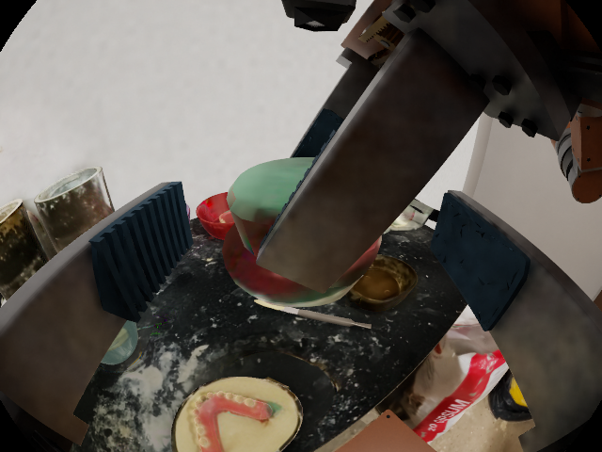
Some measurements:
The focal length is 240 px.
(1) Tell me if the tool tip is pointed at the surface at column 365, row 47 with no more than 0.05 metres of miss.
Solution: Nope
(2) Where's the surface at column 288, row 394 relative to you, gripper frame, all three ways, in meters?
Solution: Left 0.014 metres; down 0.153 metres; forward 0.008 metres
(3) The gripper should point straight at the surface at column 296, row 148. How far must it move in each in-plane direction, in meters?
Solution: Left 0.008 metres; up 0.013 metres
(4) Is the surface at column 296, row 148 still farther away than 0.03 metres along the line the tool tip is pointing?
Solution: Yep
(5) Would moving the gripper 0.041 metres in its pointing direction leave it still before the surface at column 365, row 47?
Solution: Yep
